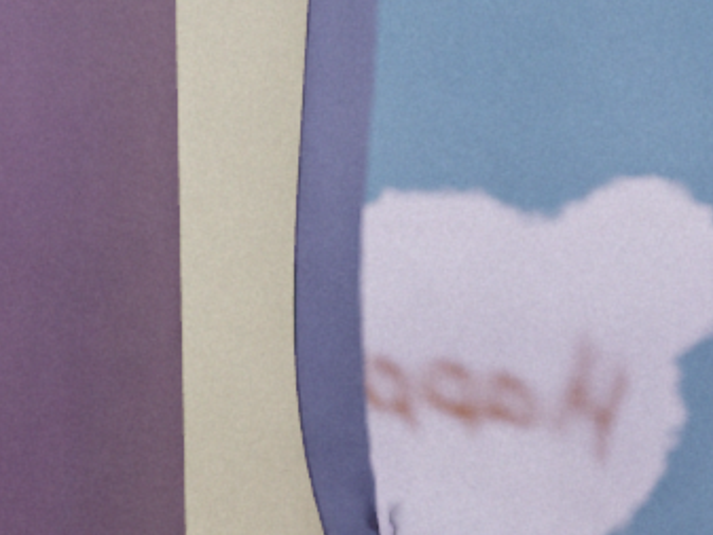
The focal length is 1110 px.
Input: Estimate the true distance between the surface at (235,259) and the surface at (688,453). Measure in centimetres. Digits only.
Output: 9.7
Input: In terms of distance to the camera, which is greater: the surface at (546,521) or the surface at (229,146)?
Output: surface at (229,146)
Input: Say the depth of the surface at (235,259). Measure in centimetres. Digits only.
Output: 21.3
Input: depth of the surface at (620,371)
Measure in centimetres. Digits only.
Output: 14.8
